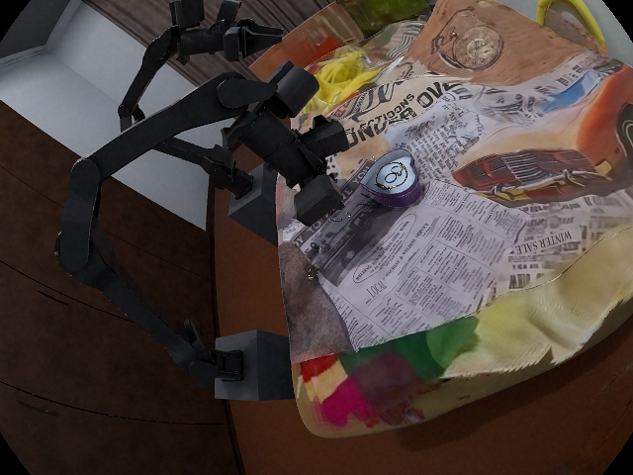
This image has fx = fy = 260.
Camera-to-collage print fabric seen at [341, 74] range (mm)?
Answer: About 843 millimeters
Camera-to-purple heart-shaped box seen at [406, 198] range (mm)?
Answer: About 379 millimeters
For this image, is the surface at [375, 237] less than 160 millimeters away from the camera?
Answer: No
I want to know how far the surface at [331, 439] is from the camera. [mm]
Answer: About 793 millimeters
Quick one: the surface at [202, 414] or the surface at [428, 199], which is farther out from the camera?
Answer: The surface at [202, 414]
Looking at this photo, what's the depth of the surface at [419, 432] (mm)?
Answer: About 637 millimeters
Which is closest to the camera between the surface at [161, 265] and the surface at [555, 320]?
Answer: The surface at [555, 320]
